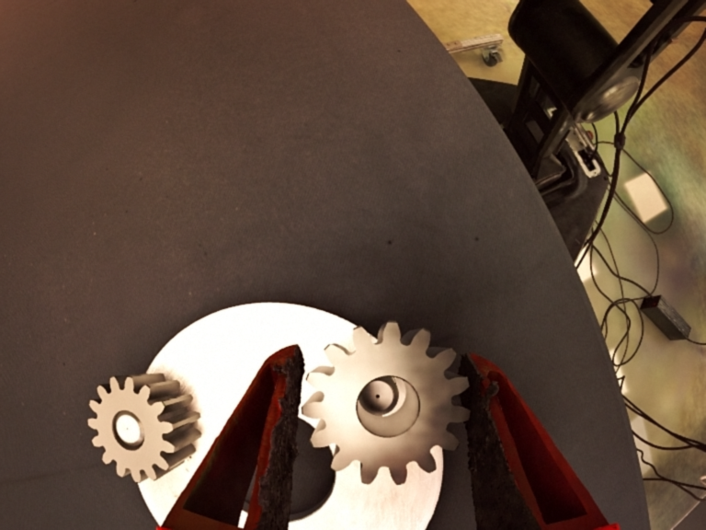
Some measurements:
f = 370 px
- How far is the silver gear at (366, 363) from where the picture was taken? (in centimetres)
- Close to 8.6 centimetres.
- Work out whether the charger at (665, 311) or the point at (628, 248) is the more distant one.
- The point at (628, 248) is more distant.
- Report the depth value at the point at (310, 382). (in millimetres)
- Approximately 85 millimetres.
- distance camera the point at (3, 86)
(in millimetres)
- It's 193 millimetres away.
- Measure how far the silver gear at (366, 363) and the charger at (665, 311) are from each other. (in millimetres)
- About 1369 millimetres apart.
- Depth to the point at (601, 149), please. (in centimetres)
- 115.8 centimetres or so.
